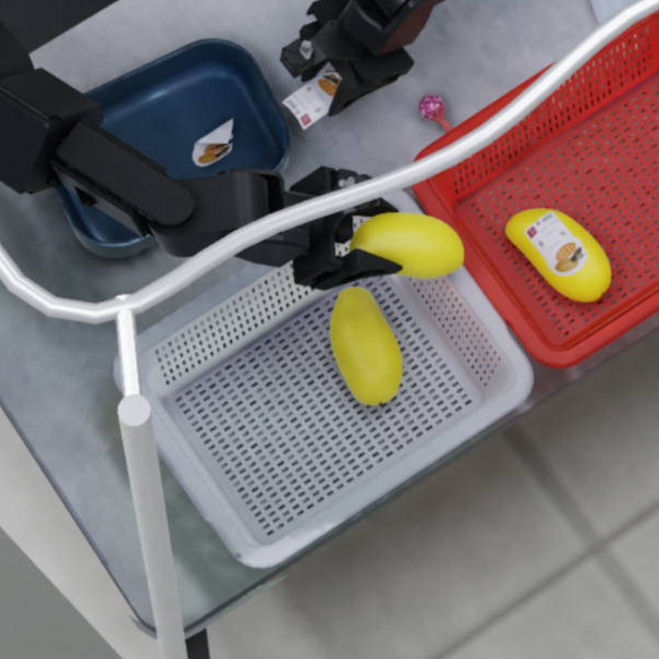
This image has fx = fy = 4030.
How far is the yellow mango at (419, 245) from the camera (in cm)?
410.3
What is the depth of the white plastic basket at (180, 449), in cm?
398.5
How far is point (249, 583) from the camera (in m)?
3.979
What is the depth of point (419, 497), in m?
4.770
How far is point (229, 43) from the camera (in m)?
4.107
